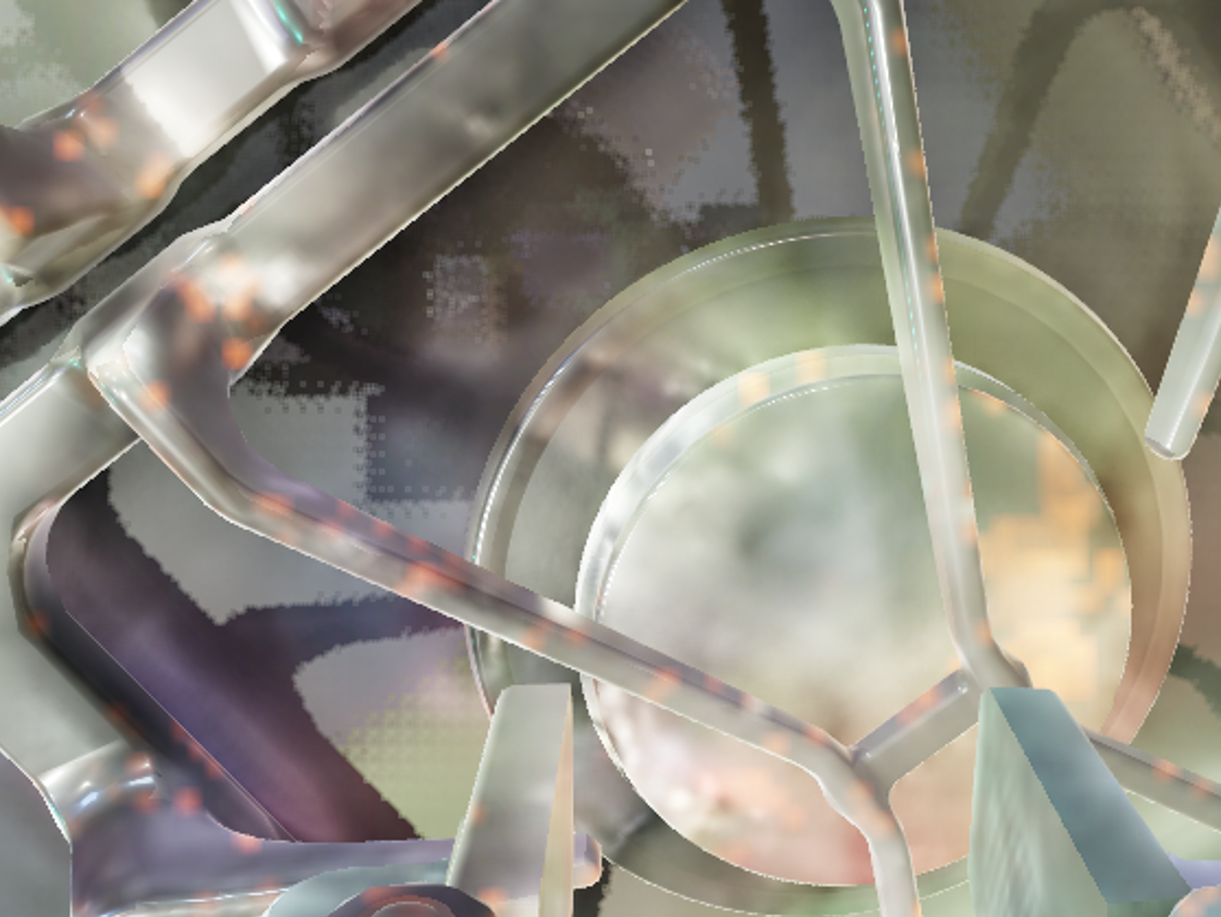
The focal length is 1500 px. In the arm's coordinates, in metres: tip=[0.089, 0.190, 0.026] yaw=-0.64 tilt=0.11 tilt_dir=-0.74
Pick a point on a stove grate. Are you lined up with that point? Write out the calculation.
Stove grate: pixel (193, 75)
Going straight down, the gripper lands at: (662, 495)
Error right in the picture ~ -0.063 m
Error up in the picture ~ 0.059 m
Picture right, in the arm's axes = (cos(yaw), sin(yaw)) = (cos(-0.64), sin(-0.64)) = (0.802, -0.597)
Picture up, in the arm's axes = (-sin(yaw), cos(yaw)) = (0.597, 0.802)
Move = error right * picture right + error up * picture up = -0.063 * (0.802, -0.597) + 0.059 * (0.597, 0.802) = (-0.015, 0.085) m
Target = tip + move = (0.089, 0.190) + (-0.015, 0.085) = (0.074, 0.275) m
Length of the move = sqrt((-0.015)**2 + 0.085**2) = 0.086 m
Lined up (within 0.02 m)? 0.086 >= 0.02, so no
